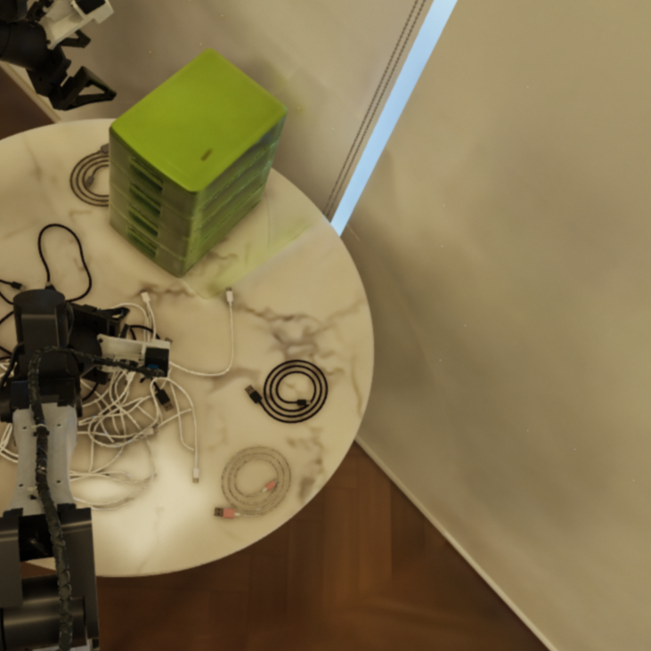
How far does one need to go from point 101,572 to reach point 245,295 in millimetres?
502

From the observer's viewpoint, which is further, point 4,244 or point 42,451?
point 4,244

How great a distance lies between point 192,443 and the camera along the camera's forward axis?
1.211m

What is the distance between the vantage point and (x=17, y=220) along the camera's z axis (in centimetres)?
129.8

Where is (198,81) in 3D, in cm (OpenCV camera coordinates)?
(-19.0, -36.3, 118.8)

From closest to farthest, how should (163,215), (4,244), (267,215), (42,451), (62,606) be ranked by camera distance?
(62,606) < (42,451) < (163,215) < (4,244) < (267,215)

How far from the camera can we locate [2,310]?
1.228 metres

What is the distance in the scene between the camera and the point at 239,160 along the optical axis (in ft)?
3.857

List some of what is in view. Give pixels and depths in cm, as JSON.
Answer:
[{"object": "long black cable", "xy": [16, 286], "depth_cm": 124.1}, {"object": "beige cable", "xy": [218, 510], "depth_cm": 116.9}]

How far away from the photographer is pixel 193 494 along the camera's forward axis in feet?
3.865

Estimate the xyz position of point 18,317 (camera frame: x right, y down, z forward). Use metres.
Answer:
(-0.348, -0.009, 0.894)

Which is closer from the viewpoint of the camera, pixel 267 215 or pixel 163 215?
pixel 163 215

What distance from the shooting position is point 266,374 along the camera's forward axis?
4.234 feet

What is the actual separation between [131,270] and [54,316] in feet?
1.441

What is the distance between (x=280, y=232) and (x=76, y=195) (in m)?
0.352

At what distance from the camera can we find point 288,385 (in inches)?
50.86

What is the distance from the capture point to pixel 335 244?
56.38 inches

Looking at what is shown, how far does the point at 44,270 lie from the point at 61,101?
1.142 ft
